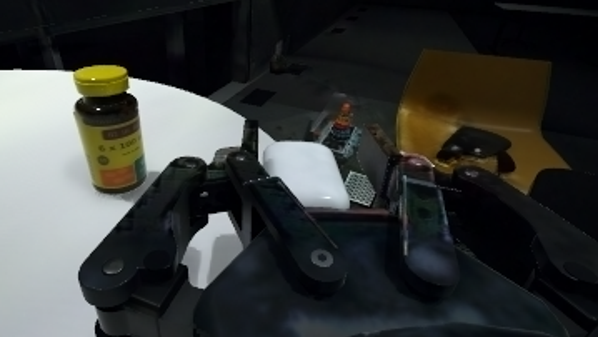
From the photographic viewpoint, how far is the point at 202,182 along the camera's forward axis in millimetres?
111

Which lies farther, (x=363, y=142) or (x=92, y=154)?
(x=92, y=154)

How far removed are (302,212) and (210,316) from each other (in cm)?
3.5

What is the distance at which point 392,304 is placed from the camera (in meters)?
0.077

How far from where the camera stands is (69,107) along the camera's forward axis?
402 mm

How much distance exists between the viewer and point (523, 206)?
113 millimetres

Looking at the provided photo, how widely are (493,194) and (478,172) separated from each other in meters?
0.014

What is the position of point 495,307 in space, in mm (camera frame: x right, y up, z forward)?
(43, -31, 81)

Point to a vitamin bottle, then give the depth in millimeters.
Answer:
(112, 147), 239 millimeters

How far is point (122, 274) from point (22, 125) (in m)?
0.419

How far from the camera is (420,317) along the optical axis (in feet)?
0.248

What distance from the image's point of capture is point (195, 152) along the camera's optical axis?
343mm

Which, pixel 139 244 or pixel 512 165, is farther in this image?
pixel 512 165

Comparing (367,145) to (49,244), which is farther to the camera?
(49,244)

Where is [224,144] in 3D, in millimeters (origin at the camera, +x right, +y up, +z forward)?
(-93, 30, 366)

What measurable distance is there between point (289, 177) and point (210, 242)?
0.119 metres

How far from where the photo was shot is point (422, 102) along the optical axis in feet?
3.929

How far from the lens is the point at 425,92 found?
1184mm
